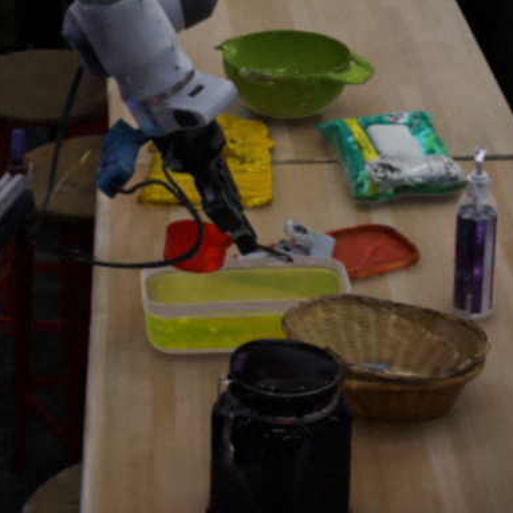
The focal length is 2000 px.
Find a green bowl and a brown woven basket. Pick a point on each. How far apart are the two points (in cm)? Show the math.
Green bowl: pixel (323, 72), depth ≈ 285.8 cm
Brown woven basket: pixel (332, 326), depth ≈ 224.6 cm
Gap in the image plane ≈ 31.4 cm
Depth gap = 285.8 - 224.6 = 61.2 cm
Total distance = √(gap in the image plane² + depth gap²) = √(31.4² + 61.2²) = 68.8 cm
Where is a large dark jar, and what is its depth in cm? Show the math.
Pixel: (275, 382)
Edges: (210, 425), (353, 427)
Apparent size = √((353 - 210)² + (427 - 425)²) = 143 px
Real size ≈ 13.8 cm
Distance = focal length · real size / apparent size = 2000 · 13.8 / 143 = 193.0 cm
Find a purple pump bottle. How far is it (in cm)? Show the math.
Pixel: (469, 294)
Edges: (454, 255), (494, 257)
Apparent size = √((494 - 454)² + (257 - 255)²) = 40 px
Real size ≈ 4.7 cm
Distance = focal length · real size / apparent size = 2000 · 4.7 / 40 = 235.0 cm
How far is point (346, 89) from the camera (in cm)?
303.9
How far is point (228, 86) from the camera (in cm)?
218.1
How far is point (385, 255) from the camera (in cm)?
252.8
